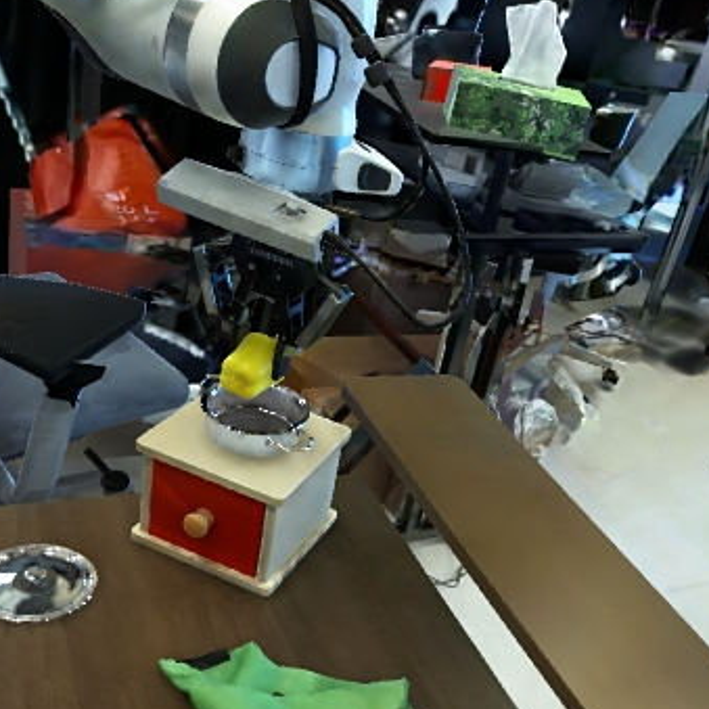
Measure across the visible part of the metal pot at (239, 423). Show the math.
True size ~ 9.4 cm
Opposite edges: (204, 415), (309, 415)
Size in the image = 309 - 204 = 105 px
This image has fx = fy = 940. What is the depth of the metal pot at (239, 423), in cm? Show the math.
Depth = focal length * true size / size in the image = 940 * 9.4 / 105 = 84.2 cm
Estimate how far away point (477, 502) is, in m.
0.849
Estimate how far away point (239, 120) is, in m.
0.639
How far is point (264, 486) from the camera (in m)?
0.822
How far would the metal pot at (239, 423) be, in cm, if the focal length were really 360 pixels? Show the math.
Depth = focal length * true size / size in the image = 360 * 9.4 / 105 = 32.2 cm
